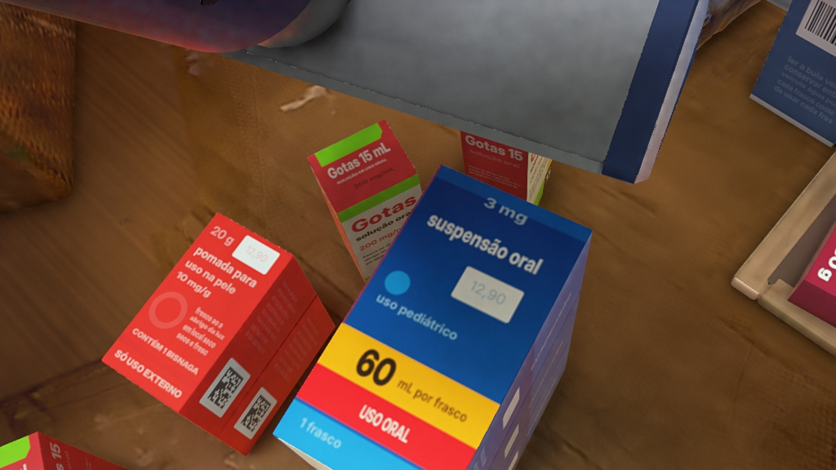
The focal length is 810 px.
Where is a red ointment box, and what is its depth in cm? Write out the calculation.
Position in the image: (187, 330)
Edge pixels: (157, 399), (269, 241)
Apparent size = √((269 − 157)² + (399 − 241)²) = 194 px
Real size ≈ 7.7 cm
Distance from the camera = focal length × real size ÷ apparent size = 810 × 7.7 ÷ 194 = 32.1 cm
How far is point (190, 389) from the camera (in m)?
0.317
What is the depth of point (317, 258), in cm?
43.6
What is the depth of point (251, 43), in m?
0.133
